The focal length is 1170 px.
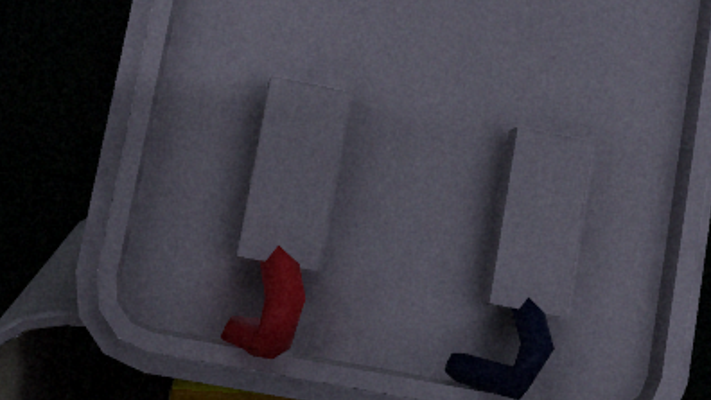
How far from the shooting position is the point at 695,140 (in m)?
0.06

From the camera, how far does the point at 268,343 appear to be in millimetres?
54

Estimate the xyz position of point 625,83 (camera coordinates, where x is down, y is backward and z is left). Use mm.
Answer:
(-6, -62, -14)

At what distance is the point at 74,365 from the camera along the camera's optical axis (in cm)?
9.6

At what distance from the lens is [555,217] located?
0.193ft

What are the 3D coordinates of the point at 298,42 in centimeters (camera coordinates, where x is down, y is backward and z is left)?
(-0.8, -5.9, 0.3)

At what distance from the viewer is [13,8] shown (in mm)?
90

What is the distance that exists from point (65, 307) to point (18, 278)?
2.8cm

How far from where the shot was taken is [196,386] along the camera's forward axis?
0.266 feet

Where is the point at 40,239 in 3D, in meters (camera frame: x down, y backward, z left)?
(0.003, -0.096, 0.026)

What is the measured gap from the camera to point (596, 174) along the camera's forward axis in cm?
6.1

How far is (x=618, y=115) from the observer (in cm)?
6.2

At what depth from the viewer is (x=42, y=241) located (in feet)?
0.31

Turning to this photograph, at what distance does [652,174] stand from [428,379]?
0.02 meters

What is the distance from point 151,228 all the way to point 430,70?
1.6cm
